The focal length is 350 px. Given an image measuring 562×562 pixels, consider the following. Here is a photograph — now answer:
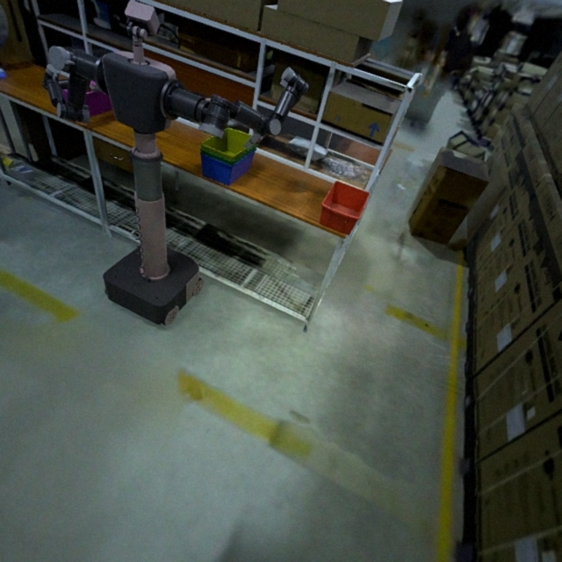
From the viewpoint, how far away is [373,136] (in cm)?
205.4

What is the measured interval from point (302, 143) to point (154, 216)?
4.280ft

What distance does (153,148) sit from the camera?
68.26 inches

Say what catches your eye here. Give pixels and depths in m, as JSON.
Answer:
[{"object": "carton", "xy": [278, 19], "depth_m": 1.915}, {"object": "red plastic bin", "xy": [335, 211], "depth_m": 1.832}]

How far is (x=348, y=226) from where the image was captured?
1.901 metres

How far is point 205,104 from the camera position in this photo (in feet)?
4.795

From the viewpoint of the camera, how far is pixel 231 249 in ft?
9.364

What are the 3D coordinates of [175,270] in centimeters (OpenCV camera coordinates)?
(-73.1, -7.6, 239.5)

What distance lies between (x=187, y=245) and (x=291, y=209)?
3.692 feet

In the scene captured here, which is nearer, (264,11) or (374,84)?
(264,11)

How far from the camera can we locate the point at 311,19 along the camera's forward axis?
1.851m

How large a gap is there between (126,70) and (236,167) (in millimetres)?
731

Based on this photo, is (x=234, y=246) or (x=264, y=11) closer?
(x=264, y=11)

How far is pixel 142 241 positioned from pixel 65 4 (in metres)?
2.054

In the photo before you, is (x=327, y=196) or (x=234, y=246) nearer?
(x=327, y=196)

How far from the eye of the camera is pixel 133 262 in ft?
7.760

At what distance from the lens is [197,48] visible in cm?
224.2

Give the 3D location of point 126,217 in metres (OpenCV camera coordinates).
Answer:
(-1.281, -0.529, 2.882)
